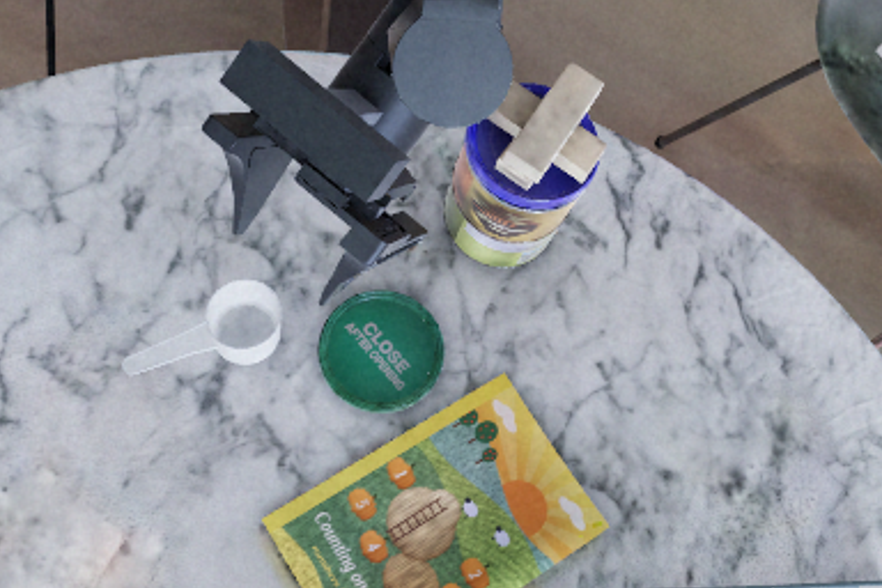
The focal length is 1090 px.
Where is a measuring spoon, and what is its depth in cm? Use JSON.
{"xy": [237, 341], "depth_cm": 73.7}
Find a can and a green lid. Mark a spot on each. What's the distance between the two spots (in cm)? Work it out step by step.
Can: pixel (540, 223), depth ≈ 71.0 cm
Green lid: pixel (396, 366), depth ≈ 75.6 cm
Gap across the image ≈ 14.0 cm
Depth gap = 75.6 - 71.0 = 4.6 cm
Distance = sqrt(gap across the image^2 + depth gap^2) = sqrt(14.0^2 + 4.6^2) = 14.7 cm
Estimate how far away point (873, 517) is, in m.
0.82
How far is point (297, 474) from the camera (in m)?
0.72
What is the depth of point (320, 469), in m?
0.73
